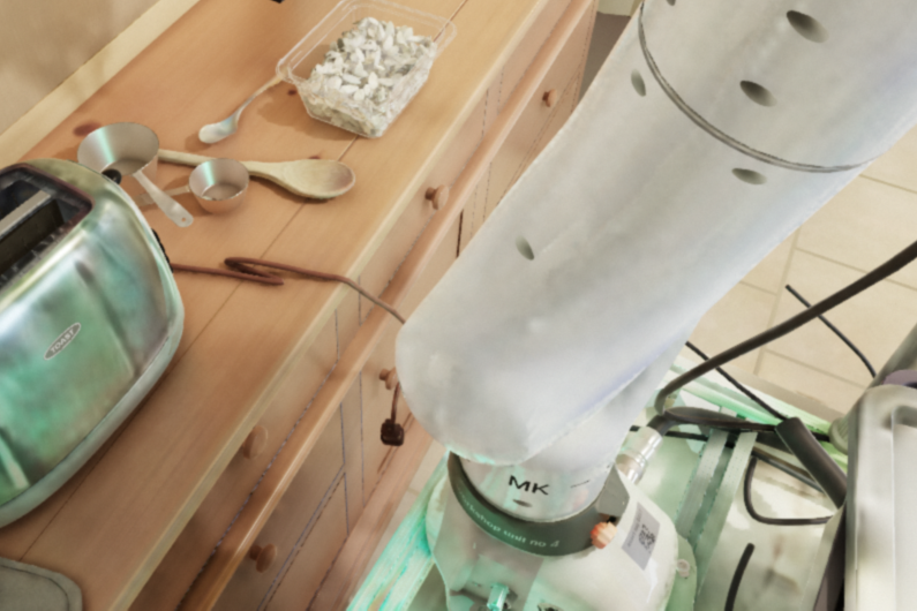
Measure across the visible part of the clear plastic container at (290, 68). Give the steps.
Physical size ≈ 17.0 cm
Edges: (314, 117), (406, 6)
Apparent size = √((406 − 314)² + (117 − 6)²) = 144 px
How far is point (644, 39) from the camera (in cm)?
34.8
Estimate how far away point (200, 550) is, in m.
0.910
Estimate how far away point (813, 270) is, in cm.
195.7
